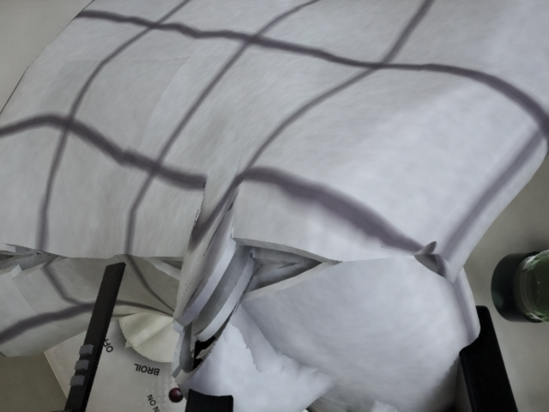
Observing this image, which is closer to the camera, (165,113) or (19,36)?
(165,113)

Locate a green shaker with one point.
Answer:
(542, 284)

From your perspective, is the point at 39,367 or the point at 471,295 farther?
the point at 39,367

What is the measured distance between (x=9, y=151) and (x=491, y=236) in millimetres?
376

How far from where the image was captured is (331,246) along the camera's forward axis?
113mm

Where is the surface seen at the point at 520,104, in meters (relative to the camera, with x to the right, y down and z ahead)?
(0.042, -0.017, 0.128)

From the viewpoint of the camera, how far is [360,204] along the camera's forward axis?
114mm

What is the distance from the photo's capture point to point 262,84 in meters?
0.149

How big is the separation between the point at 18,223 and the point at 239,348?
91 millimetres

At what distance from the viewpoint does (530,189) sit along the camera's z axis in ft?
1.493

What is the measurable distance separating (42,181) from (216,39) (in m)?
0.056

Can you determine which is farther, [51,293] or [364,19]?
[51,293]

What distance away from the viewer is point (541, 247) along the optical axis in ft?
1.534

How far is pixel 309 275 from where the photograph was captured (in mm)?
114

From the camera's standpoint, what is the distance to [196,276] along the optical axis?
119mm

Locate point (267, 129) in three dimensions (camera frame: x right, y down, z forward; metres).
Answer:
(-0.001, -0.014, 0.135)

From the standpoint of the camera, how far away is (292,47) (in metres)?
0.157

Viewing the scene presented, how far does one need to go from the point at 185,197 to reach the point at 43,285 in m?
0.066
